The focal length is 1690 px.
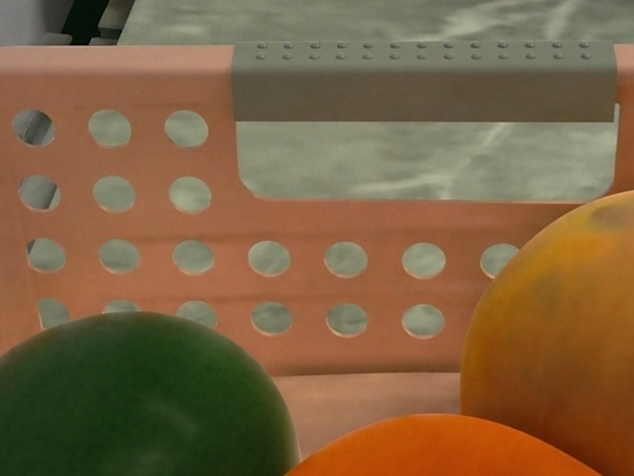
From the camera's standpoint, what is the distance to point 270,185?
472mm

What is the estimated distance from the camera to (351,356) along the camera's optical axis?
380 millimetres

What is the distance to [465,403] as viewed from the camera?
317 mm

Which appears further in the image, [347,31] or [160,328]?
[347,31]

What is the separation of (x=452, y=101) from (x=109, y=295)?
90mm

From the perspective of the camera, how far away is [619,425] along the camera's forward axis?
0.286 metres

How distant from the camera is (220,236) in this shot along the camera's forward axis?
36.7 centimetres

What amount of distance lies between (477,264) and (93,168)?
85mm

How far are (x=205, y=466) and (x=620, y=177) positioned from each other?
0.118 meters

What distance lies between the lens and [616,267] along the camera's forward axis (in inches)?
11.62

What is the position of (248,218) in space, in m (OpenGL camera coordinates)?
(-0.015, 0.004, -0.364)

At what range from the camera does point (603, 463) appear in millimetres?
289

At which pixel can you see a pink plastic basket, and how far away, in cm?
(93, 79), 34.9 cm

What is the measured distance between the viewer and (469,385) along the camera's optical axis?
0.314m

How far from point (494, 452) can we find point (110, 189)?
0.230 meters

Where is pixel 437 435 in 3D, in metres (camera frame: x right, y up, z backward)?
(0.018, -0.030, -0.260)

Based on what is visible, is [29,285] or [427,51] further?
[29,285]

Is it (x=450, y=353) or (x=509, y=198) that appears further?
(x=509, y=198)
